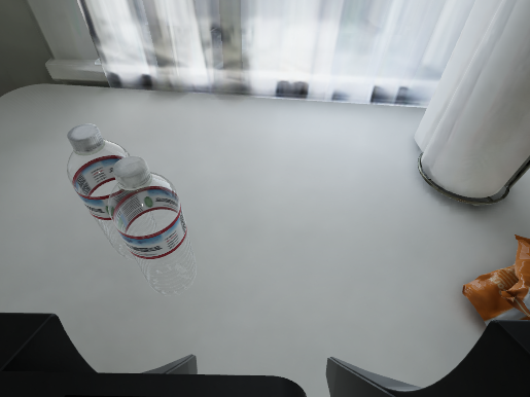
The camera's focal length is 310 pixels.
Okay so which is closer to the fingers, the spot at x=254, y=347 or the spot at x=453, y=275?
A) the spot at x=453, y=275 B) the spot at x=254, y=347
B
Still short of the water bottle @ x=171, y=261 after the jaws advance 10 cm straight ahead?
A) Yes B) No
A
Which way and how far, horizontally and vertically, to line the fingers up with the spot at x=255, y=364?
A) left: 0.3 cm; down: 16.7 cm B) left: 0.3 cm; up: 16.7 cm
A
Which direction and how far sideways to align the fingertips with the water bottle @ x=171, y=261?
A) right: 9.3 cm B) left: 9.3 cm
B
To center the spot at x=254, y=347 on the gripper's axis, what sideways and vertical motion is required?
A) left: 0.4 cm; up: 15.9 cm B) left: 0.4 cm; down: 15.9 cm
B
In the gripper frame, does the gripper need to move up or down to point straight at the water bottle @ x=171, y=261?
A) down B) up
A
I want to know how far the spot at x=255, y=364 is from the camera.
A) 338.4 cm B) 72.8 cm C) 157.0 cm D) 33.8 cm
D
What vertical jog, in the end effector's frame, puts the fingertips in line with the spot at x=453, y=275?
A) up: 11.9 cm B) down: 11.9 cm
B
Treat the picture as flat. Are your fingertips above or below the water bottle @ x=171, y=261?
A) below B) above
A
